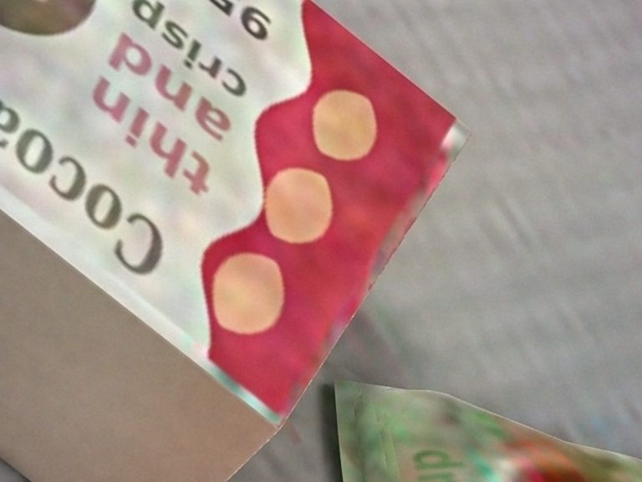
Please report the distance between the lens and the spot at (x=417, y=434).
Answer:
Approx. 66.3cm.
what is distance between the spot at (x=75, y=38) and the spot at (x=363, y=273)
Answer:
Approx. 6.7cm.
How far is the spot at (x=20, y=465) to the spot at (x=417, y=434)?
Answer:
Approx. 8.3cm.
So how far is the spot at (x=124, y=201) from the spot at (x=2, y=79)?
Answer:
Approx. 3.0cm.
